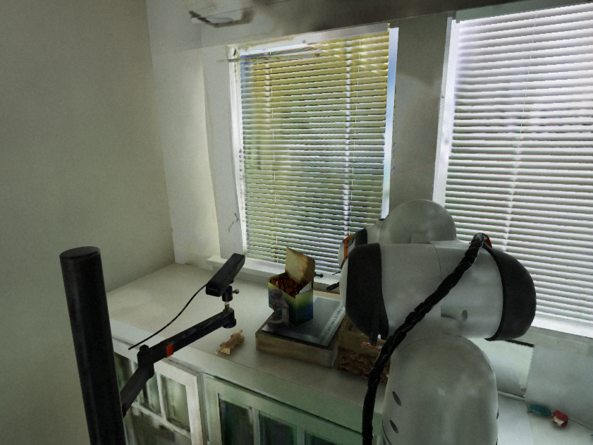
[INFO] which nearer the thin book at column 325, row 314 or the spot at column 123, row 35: The thin book at column 325, row 314.
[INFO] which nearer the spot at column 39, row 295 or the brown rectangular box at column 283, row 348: The brown rectangular box at column 283, row 348.
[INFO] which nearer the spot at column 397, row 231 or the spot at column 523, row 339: The spot at column 397, row 231.
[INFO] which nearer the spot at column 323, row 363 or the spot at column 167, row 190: The spot at column 323, row 363.
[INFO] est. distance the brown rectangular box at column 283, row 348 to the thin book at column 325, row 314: 17.3cm.
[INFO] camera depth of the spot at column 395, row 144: 99.9cm.
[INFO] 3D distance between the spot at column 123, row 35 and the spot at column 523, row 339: 176.4cm.
